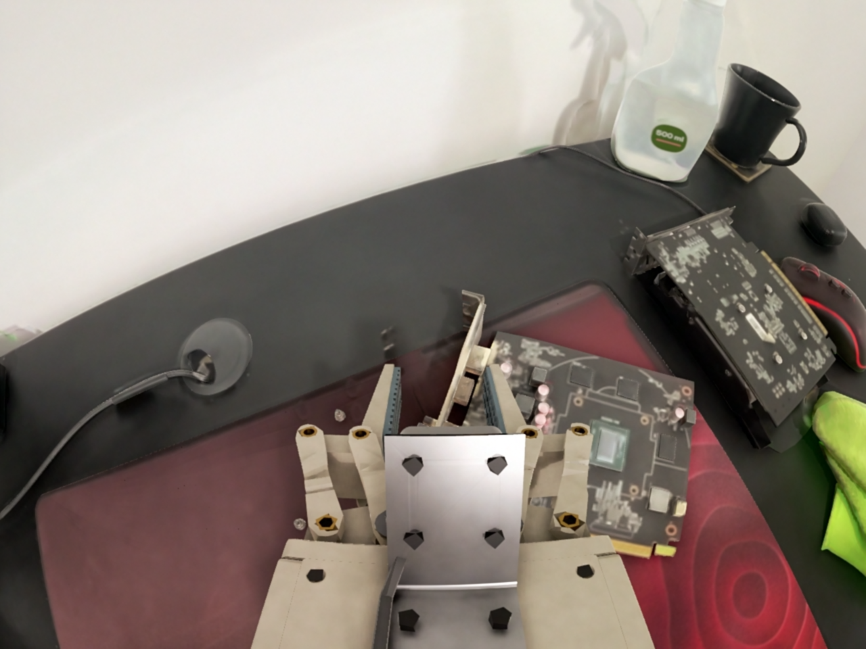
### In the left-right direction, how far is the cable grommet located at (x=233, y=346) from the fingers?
13.6 cm to the left, more or less.

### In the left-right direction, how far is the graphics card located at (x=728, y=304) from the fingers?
19.5 cm to the right, more or less.

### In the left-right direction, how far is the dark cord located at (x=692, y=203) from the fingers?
24.2 cm to the right, more or less.

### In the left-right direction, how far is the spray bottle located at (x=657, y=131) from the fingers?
19.3 cm to the right, more or less.

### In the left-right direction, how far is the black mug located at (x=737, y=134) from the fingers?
33.1 cm to the right, more or less.

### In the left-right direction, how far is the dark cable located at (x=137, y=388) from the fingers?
19.7 cm to the left, more or less.

